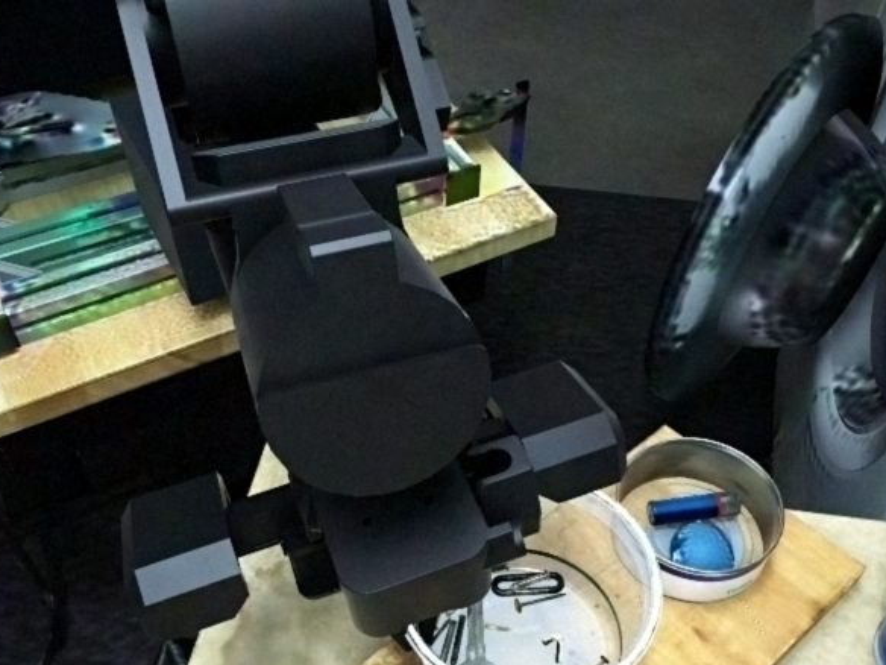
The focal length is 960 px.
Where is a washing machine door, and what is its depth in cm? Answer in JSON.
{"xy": [789, 158], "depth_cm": 109.3}
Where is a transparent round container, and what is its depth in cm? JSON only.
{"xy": [616, 564], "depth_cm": 45.4}
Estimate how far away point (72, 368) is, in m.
0.845
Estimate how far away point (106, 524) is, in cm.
162.6
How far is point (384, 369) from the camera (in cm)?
22.7
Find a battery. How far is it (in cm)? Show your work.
Position in the image: (701, 503)
Endpoints: (648, 514), (740, 502)
Size in the image = √((740 − 648)² + (514 − 502)²) = 93 px
True size ≈ 5.1 cm
Distance = focal length × true size / size in the image = 960 × 5.1 / 93 = 52.6 cm
